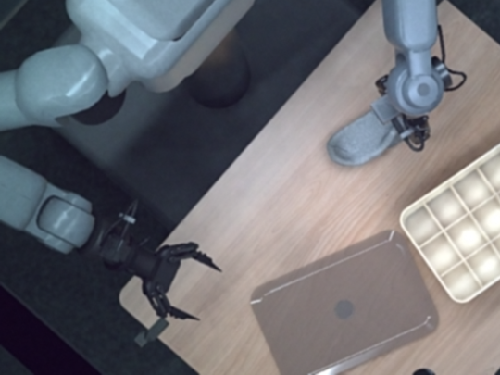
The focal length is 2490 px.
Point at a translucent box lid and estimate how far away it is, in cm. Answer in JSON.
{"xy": [356, 319], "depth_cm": 440.9}
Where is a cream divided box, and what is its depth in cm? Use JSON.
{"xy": [489, 209], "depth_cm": 442.5}
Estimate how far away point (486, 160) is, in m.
4.422
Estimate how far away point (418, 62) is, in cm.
409.8
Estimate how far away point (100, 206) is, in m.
5.082
